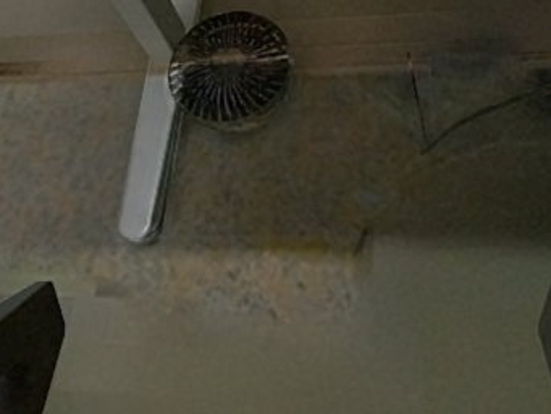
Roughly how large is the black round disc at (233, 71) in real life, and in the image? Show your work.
Real size: about 20.8 cm
Endpoints: (189, 117), (278, 27)
Size in the image = sqrt((278 - 189)^2 + (117 - 27)^2) = 127 px
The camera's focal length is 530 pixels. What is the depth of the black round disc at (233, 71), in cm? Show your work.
Distance from the camera = focal length * real size / size in the image = 530 * 20.8 / 127 = 86.8 cm
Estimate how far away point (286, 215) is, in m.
0.816
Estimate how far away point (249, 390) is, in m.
0.712
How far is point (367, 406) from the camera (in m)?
0.682
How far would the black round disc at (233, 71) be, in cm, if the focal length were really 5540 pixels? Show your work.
Distance from the camera = focal length * real size / size in the image = 5540 * 20.8 / 127 = 907.3 cm
